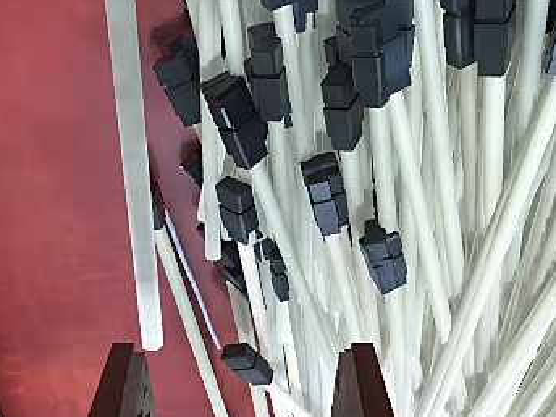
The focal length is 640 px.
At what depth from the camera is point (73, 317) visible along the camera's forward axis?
256 mm

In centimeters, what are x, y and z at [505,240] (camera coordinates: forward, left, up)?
(18.6, -6.5, -0.9)

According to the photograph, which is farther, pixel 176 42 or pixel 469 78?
pixel 176 42

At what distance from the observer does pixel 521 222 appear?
194 millimetres

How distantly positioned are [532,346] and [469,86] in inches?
3.42

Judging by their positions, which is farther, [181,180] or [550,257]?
[181,180]

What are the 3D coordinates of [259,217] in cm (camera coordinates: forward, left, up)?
(21.2, 0.6, -0.3)

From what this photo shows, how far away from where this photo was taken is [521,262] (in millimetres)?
209

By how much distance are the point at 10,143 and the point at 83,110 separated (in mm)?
28

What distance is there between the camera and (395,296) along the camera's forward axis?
20.2cm

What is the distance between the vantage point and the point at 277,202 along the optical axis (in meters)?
0.20

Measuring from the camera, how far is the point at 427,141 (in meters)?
0.18

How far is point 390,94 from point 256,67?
35 mm

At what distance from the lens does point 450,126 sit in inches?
7.22

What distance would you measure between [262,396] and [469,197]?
0.13 m

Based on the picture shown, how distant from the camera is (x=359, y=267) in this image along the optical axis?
8.26 inches

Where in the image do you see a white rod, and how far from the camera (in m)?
[139,230], 0.128 m

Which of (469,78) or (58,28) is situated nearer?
(469,78)
